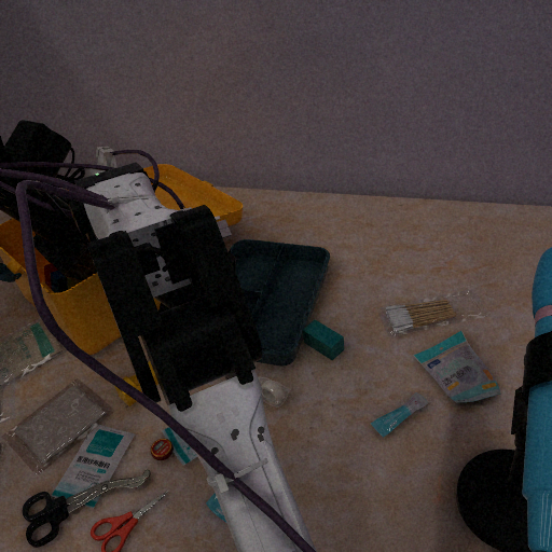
Q1. What depth does the camera see the point at <542, 198> at in metres? Use a full sentence.
A1. In this image, the depth of the point at <542, 198> is roughly 0.998 m.

Q2. Which one is farther, camera-wise: the teal small block at <331, 341> or the black handled bandage scissors at <58, 508>? Use a full sentence.
A2. Checking the teal small block at <331, 341> against the black handled bandage scissors at <58, 508>, the farther from the camera turns out to be the teal small block.

Q3. quick q: the orange handled small scissors at <115, 520> under 0.5 m from the cam?
A3. No.

